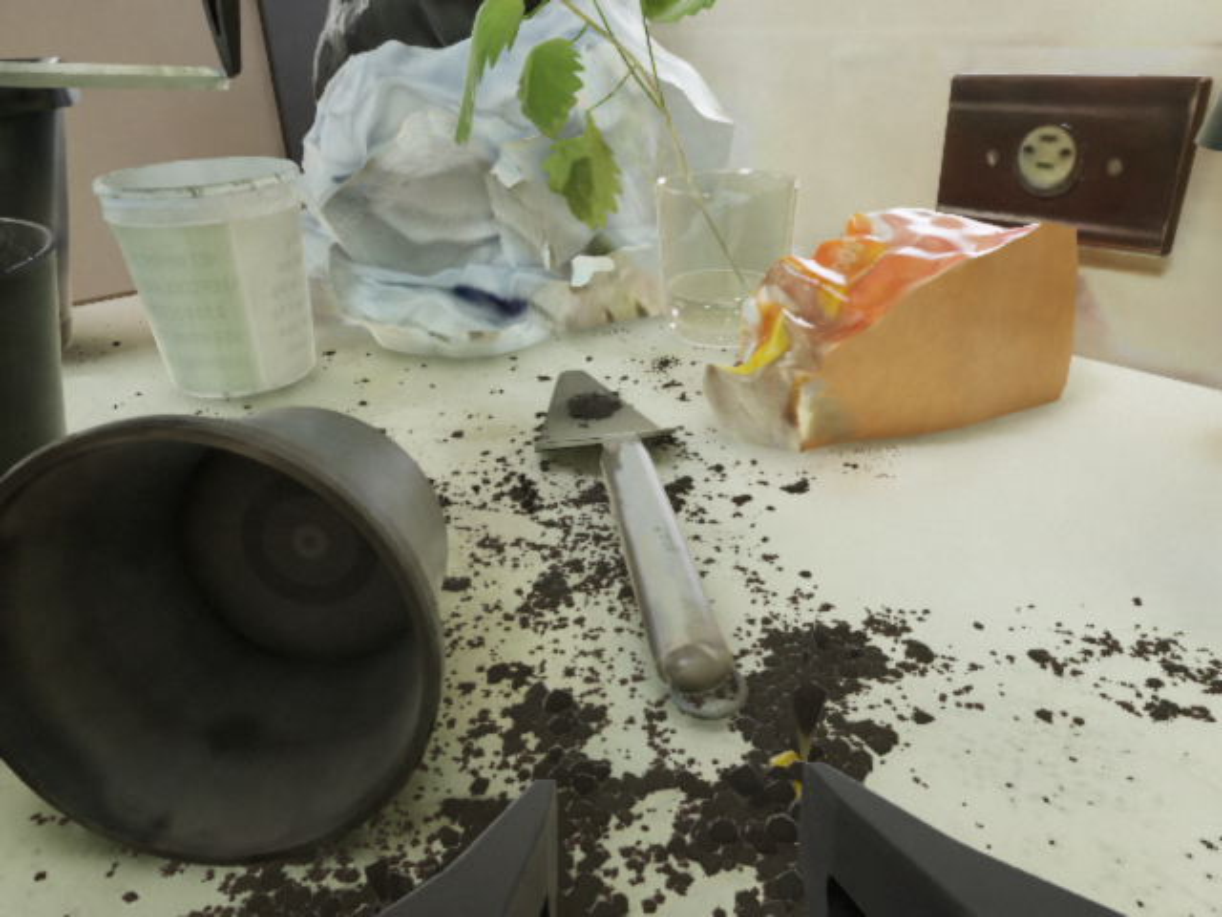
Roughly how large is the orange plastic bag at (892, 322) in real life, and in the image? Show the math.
Physical size ≈ 15.0 cm
Edges: (740, 345), (1076, 296)
Size in pixels = √((1076 − 740)² + (345 − 296)²) = 340 px
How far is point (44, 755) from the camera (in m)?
0.195
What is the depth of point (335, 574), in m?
0.249
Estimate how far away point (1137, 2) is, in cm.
39.0
